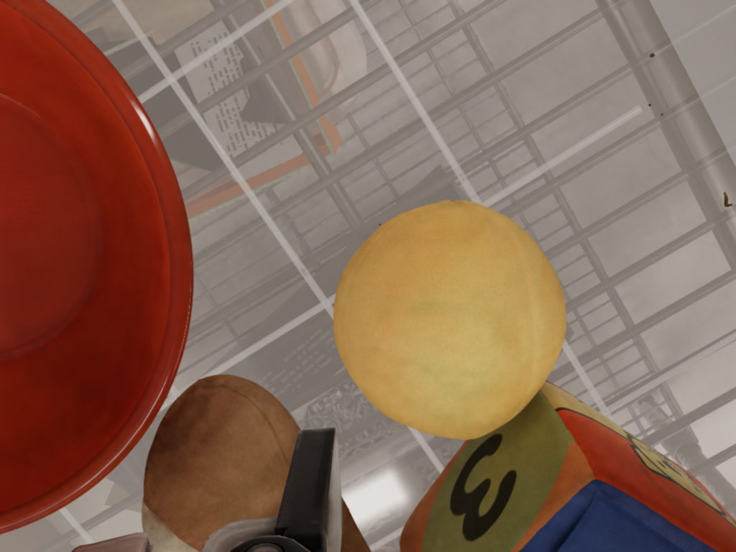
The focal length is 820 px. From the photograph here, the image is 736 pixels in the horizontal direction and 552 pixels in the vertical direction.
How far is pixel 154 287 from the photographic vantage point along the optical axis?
0.23m

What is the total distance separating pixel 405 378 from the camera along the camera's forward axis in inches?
8.27

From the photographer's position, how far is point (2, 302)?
260mm

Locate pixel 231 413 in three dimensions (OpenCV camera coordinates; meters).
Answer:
(-0.039, 0.039, 0.231)

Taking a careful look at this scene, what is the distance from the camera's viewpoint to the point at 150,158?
7.86 inches

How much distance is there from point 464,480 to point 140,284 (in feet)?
0.38

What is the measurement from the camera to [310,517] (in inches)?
4.74

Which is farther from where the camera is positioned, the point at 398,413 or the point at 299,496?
the point at 398,413

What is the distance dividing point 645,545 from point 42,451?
0.17 metres

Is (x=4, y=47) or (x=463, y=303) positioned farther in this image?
(x=4, y=47)

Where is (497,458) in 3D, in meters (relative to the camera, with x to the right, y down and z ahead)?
(0.038, 0.054, 0.241)

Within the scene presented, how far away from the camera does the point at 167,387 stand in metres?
0.21

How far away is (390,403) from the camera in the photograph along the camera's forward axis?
8.59 inches

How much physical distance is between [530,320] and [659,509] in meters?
0.06

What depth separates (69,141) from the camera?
247 mm

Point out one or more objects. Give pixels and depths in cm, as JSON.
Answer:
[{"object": "yellow toy", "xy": [409, 330], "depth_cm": 20.7}]

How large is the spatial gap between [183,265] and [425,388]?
0.07 m

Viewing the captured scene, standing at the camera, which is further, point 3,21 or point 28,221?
point 28,221
